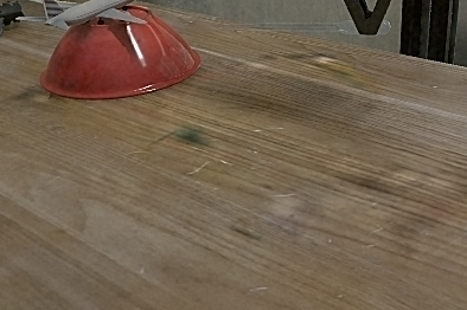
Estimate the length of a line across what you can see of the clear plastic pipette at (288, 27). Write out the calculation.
Physical span ~ 12.5 cm
Opposite edges: (218, 27), (356, 27)
Span in pixels = 356 - 218 = 138 px
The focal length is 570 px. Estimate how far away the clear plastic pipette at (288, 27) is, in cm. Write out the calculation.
Distance = focal length * physical span / span in pixels = 570 * 12.5 / 138 = 51.6 cm
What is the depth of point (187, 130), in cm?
46.6
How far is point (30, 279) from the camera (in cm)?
30.9
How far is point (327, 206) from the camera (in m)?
0.36
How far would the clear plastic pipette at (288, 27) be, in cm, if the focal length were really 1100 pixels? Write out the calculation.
Distance = focal length * physical span / span in pixels = 1100 * 12.5 / 138 = 99.6 cm
